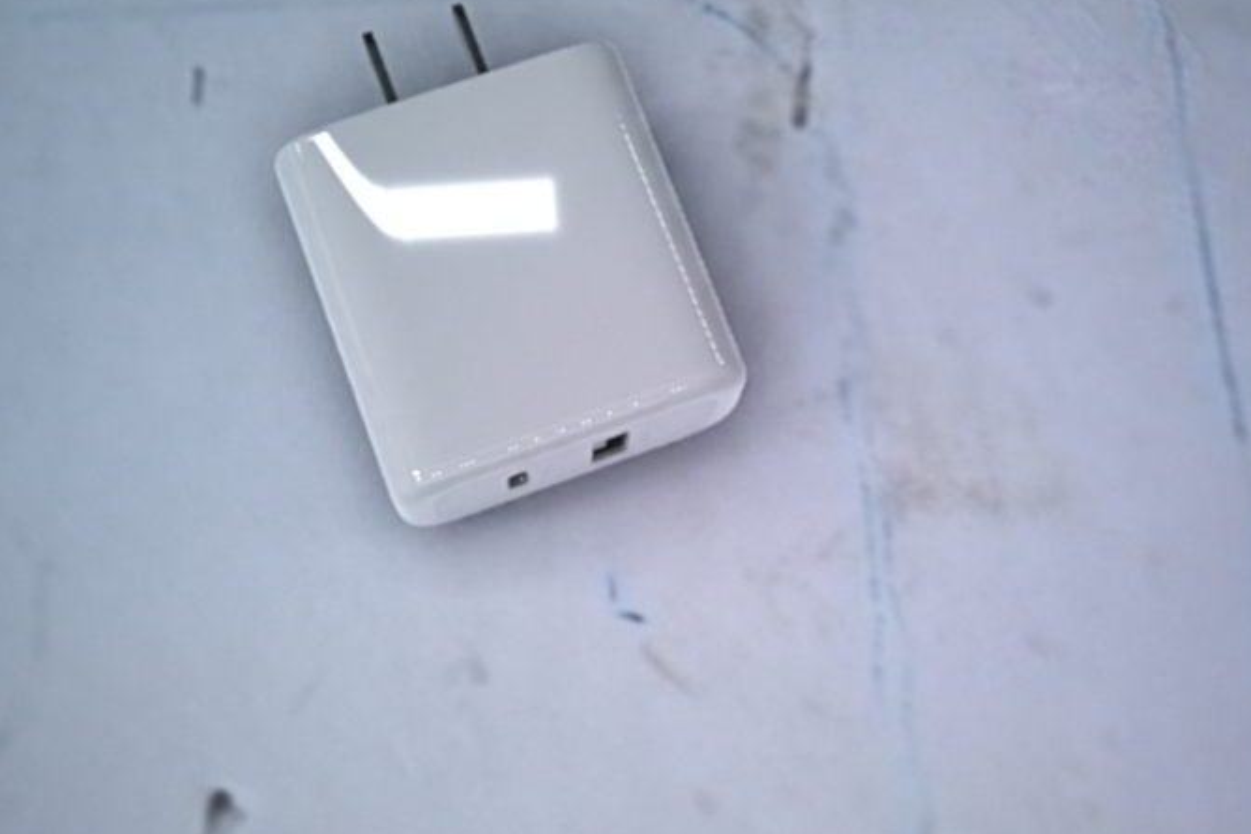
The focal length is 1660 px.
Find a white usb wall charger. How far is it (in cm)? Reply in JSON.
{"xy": [583, 304], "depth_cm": 20.6}
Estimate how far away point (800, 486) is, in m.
0.23
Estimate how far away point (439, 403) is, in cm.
20.2
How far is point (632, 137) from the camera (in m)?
0.21
